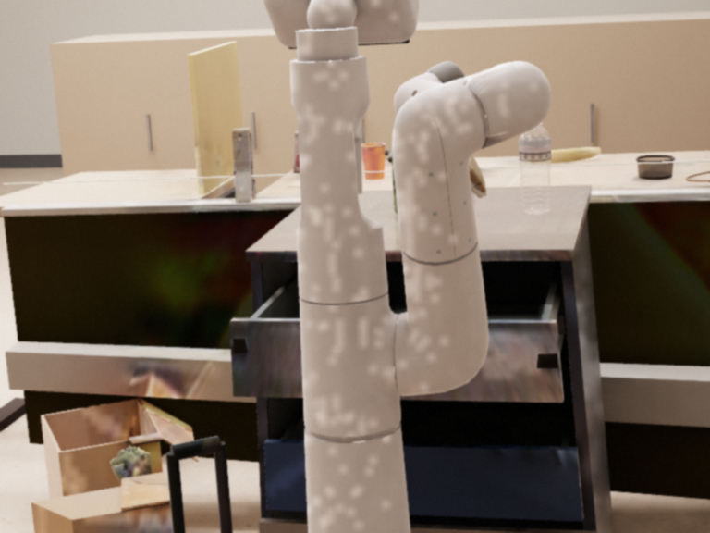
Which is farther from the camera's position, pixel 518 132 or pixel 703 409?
pixel 703 409

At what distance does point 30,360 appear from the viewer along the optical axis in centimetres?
324.5

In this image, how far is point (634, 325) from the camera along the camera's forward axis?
10.134 ft

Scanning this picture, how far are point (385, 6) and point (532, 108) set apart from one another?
0.317 m

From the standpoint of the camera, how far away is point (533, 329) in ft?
7.232

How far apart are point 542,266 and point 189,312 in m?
0.936

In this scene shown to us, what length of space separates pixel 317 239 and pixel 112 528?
101.0 centimetres

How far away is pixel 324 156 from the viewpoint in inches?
79.51

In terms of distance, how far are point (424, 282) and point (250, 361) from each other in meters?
0.461

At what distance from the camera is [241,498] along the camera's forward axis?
343.5cm

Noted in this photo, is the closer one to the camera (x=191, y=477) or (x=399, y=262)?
(x=399, y=262)

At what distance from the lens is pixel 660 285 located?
3058 millimetres

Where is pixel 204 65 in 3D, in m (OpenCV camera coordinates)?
(-0.388, -0.520, 3.528)

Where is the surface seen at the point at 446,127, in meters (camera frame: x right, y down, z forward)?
(0.124, -0.188, 1.846)

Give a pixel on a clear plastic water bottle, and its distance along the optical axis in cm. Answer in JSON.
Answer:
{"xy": [539, 183], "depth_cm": 263.5}

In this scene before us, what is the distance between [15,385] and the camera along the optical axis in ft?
10.722

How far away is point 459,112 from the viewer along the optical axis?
6.076 ft

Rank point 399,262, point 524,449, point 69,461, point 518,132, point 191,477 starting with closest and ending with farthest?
point 518,132, point 524,449, point 399,262, point 69,461, point 191,477
